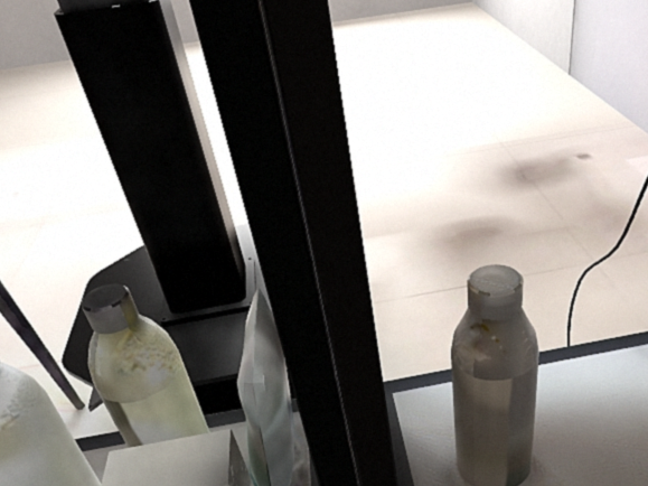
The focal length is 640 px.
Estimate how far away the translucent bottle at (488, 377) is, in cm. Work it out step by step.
Physical size ≈ 7.9 cm
Edge pixels: (452, 377), (536, 377)
Apparent size = 536 − 452 = 84 px
Distance = focal length × physical size / apparent size = 640 × 7.9 / 84 = 60.2 cm
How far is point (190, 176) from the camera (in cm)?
102.9
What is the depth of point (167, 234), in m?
1.082
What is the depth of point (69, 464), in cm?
64.9
